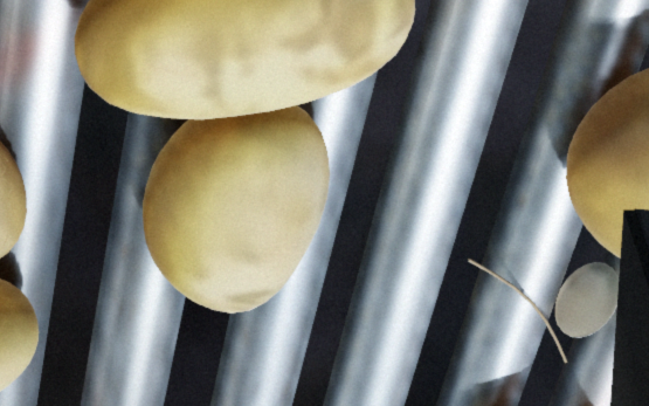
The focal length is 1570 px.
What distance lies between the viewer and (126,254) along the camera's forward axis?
0.369 m

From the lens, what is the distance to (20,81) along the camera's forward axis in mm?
336

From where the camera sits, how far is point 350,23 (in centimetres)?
30.7

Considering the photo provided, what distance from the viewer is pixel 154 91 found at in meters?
0.307

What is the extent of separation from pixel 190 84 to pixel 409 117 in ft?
0.237

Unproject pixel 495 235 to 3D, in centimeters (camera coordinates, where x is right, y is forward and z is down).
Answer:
(4.3, 39.1, 0.8)

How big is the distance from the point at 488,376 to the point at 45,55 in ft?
0.481

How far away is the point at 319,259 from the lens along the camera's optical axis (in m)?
0.377

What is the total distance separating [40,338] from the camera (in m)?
0.384

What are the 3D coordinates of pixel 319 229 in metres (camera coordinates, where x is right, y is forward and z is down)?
(-0.001, 0.371, 0.006)

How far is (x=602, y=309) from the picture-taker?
39.3 cm

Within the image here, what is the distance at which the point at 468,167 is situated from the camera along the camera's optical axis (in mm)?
366

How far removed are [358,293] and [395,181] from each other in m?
0.036

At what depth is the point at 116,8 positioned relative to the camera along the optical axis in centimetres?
29.9

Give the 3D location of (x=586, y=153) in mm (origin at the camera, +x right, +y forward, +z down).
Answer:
(57, 341, -11)

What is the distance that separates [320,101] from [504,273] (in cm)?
7.3
